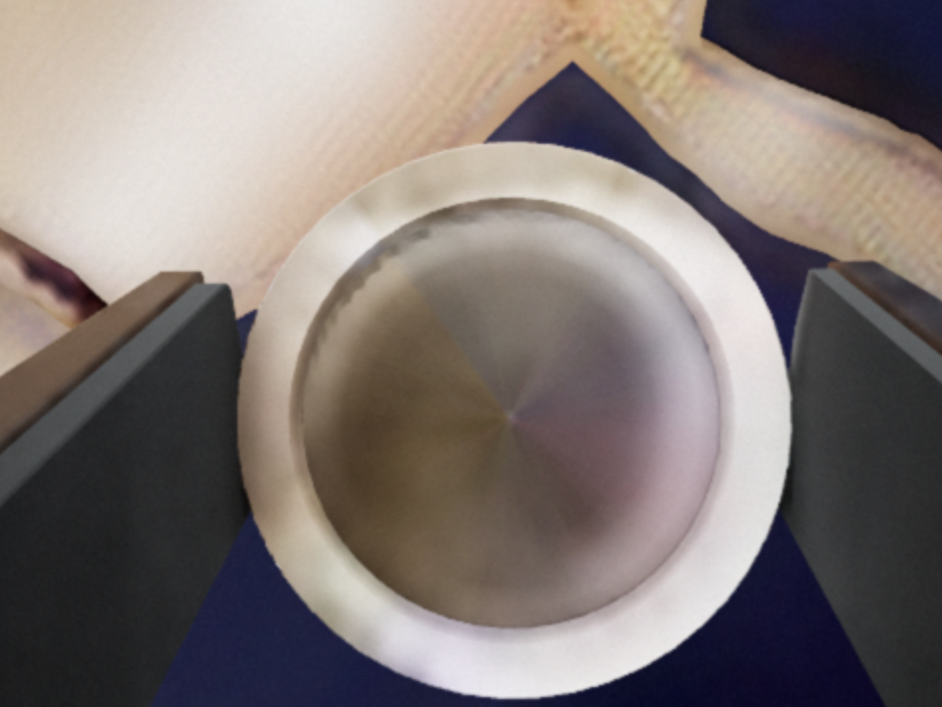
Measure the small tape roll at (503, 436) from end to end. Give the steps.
Real span ≈ 5.2 cm
Endpoints: (514, 142), (514, 698)
Span in pixels = 698 - 142 = 556 px
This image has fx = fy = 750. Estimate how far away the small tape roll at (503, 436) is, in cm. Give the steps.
Distance = focal length · real span / span in pixels = 750 · 5.2 / 556 = 7.0 cm
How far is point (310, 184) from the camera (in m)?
0.21
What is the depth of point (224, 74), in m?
0.21
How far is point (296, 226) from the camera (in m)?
0.21
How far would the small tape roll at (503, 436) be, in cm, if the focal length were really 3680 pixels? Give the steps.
Distance = focal length · real span / span in pixels = 3680 · 5.2 / 556 = 34.4 cm
